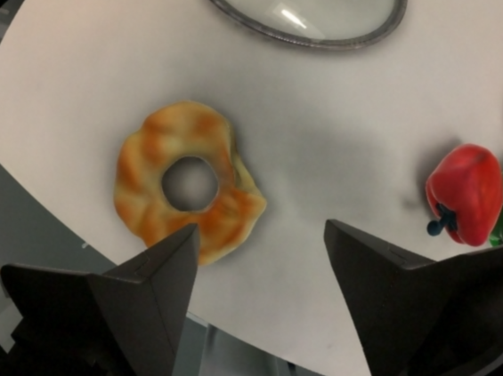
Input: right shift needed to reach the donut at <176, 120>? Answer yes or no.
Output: no
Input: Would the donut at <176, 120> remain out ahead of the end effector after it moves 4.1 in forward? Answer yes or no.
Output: no
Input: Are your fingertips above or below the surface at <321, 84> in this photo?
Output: In the photo, the fingertips are below the surface at <321, 84>.
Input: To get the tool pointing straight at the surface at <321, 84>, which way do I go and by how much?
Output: It needs 1.8 in to the right and 2.8 in up.
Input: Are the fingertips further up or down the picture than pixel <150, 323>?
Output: The fingertips are further up in the picture.
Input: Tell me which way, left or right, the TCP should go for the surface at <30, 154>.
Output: Left.
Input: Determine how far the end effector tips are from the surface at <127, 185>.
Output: approx 3.5 in
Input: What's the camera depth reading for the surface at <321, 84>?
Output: Maybe 5.9 in.
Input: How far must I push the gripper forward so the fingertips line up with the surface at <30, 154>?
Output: It's 2.8 in.
